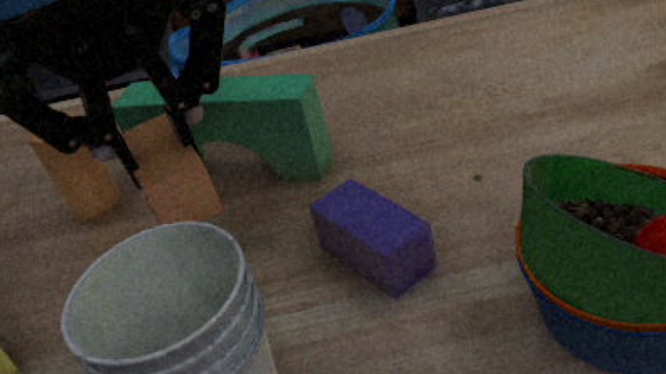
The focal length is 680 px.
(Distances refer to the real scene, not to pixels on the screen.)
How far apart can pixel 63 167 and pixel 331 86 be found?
9.52 inches

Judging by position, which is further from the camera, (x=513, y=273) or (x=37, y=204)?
(x=37, y=204)

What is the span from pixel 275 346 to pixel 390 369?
7.4 centimetres

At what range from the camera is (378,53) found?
0.671m

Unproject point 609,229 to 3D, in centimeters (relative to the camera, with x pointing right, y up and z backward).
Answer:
(15.0, -2.4, -35.7)

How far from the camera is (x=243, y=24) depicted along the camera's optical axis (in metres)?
1.037

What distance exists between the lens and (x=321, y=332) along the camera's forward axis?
412 mm

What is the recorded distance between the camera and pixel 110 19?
1.224 feet

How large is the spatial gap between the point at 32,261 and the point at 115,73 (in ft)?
0.681

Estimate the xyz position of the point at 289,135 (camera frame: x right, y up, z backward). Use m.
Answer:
(-0.032, 0.038, -0.506)

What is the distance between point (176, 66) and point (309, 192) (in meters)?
0.451

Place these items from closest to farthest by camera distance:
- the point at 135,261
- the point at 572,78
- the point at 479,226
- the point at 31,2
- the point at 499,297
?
the point at 31,2, the point at 135,261, the point at 499,297, the point at 479,226, the point at 572,78

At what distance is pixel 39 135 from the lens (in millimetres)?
385

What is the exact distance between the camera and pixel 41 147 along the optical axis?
50.9 centimetres

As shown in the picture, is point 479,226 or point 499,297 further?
point 479,226

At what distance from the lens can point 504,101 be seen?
0.558 m

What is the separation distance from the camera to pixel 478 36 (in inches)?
25.83

